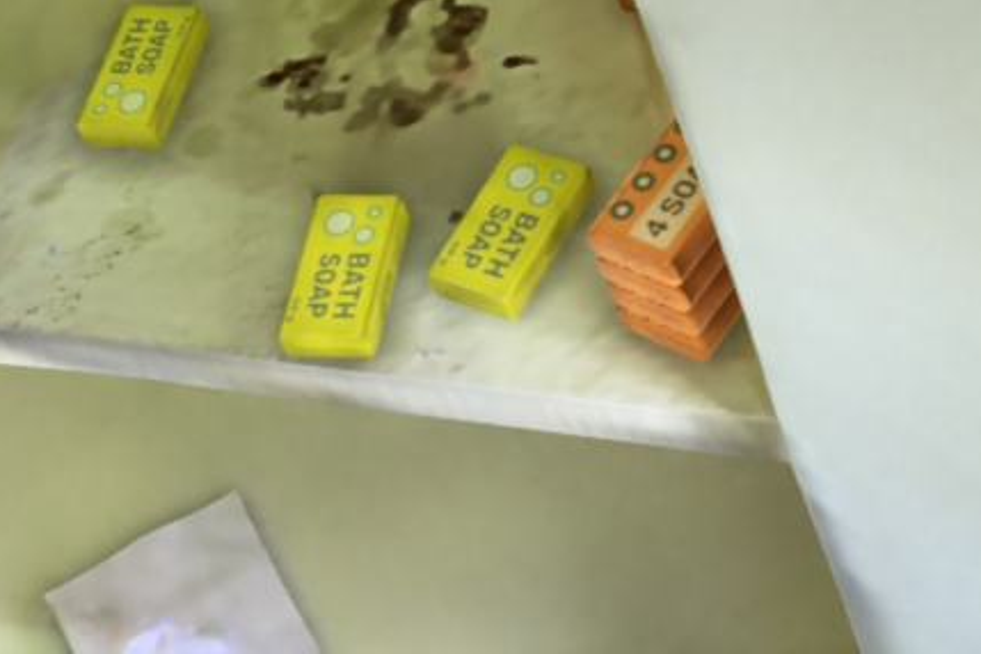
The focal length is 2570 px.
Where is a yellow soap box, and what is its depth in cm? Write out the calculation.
Pixel: (126, 101)
Edge pixels: (105, 59), (185, 93)
Size in the image = sqrt((185 - 105)**2 + (93 - 59)**2) = 87 px
Actual size ~ 3.9 cm
Distance from the camera = focal length * actual size / size in the image = 2570 * 3.9 / 87 = 115.2 cm
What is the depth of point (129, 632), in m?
1.50
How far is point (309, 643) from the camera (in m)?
1.46
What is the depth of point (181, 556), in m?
1.51
